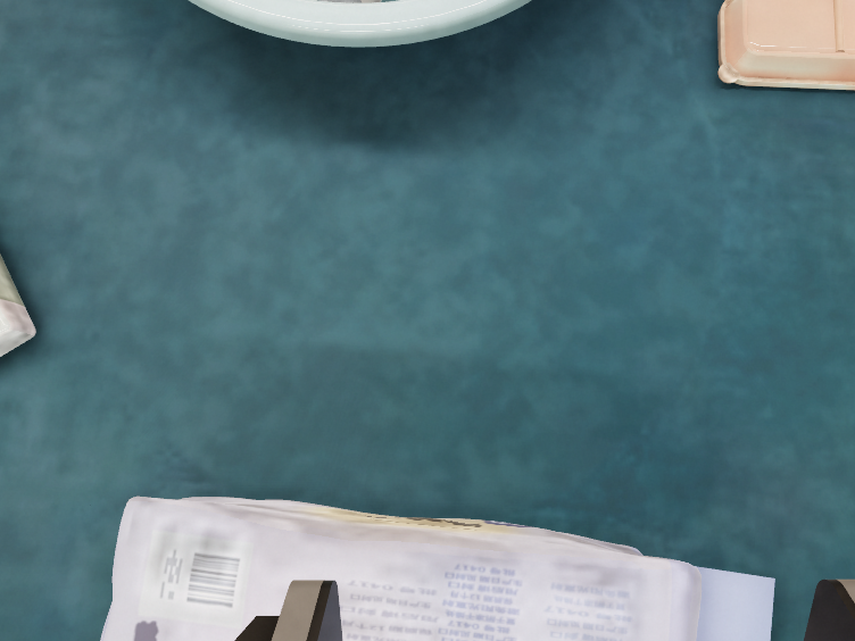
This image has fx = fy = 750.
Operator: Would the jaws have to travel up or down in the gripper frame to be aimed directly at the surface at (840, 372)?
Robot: down
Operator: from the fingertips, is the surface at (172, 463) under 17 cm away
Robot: no
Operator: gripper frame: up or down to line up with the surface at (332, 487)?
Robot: down
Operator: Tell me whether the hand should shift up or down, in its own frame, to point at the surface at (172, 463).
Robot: down
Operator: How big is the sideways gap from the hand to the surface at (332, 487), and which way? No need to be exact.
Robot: 8 cm to the left
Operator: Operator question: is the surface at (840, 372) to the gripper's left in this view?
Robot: no
